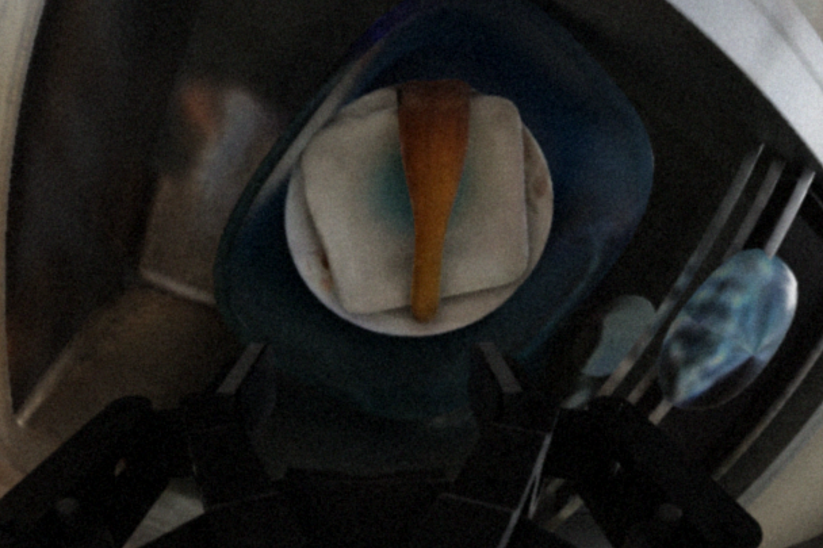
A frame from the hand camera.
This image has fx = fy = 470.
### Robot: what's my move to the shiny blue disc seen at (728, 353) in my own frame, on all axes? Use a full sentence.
To touch the shiny blue disc seen at (728, 353), the robot must shift its gripper 23.4 centimeters right, 4.7 centimeters down and 8.4 centimeters forward.

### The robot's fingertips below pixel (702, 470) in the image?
No.

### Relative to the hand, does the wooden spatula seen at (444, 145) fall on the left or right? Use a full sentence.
The wooden spatula seen at (444, 145) lies to the gripper's right.

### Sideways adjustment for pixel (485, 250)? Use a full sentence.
To be in line with pixel (485, 250), the fingertips should slide 9.1 centimeters right.

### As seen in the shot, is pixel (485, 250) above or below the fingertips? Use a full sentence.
In the shot, pixel (485, 250) is above the fingertips.

